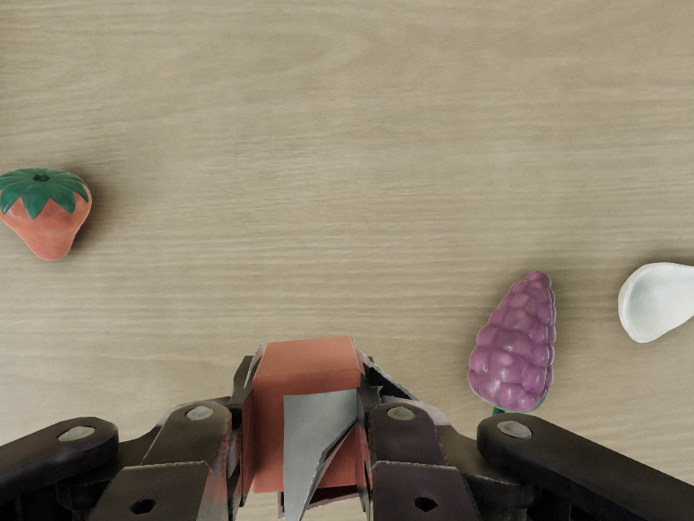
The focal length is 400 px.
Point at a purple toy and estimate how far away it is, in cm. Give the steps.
Location: (508, 386)
Edge pixels: (507, 411), (516, 282)
Size in pixels = √((516 - 507)² + (411 - 282)²) = 129 px
Physical size ≈ 6.9 cm
Depth = focal length · physical size / size in pixels = 400 · 6.9 / 129 = 21.4 cm
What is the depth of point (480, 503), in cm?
6.7
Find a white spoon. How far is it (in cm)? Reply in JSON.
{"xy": [644, 302], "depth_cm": 23.9}
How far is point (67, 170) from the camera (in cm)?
23.6
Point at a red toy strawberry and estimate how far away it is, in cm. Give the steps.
Location: (41, 199)
Edge pixels: (15, 232), (74, 174)
Size in pixels = √((74 - 15)² + (232 - 174)²) = 83 px
Physical size ≈ 4.2 cm
Depth = focal length · physical size / size in pixels = 400 · 4.2 / 83 = 20.2 cm
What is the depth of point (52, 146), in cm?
23.5
